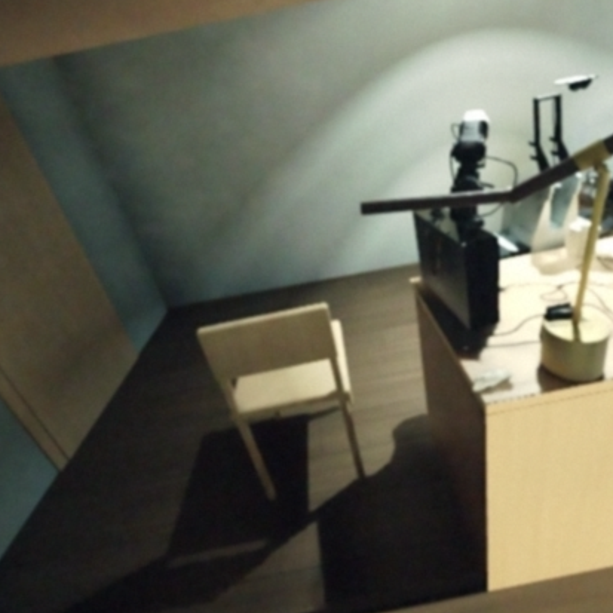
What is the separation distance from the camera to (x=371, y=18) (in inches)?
73.20

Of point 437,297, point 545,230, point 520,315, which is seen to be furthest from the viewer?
point 545,230

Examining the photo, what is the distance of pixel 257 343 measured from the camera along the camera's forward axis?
1090 millimetres

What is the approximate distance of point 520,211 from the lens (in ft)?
3.846

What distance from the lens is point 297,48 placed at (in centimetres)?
197.9

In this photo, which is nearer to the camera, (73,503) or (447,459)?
(447,459)

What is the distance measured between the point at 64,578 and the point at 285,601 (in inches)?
33.14

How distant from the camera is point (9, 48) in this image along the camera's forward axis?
0.541 m

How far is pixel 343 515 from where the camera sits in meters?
1.378

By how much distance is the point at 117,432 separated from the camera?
6.692 feet

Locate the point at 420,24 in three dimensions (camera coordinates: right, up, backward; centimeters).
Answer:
(74.2, 180.8, -185.5)

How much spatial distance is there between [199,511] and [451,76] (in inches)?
108.67

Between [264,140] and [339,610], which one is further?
[264,140]

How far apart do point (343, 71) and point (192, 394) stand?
7.293 ft

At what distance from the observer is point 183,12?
50.6 cm

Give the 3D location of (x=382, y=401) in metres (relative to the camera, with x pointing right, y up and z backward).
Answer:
(0.393, -0.435, -1.741)

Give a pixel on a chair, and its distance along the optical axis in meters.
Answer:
[261, 358], 1.121 meters

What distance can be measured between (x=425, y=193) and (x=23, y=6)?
2.468m
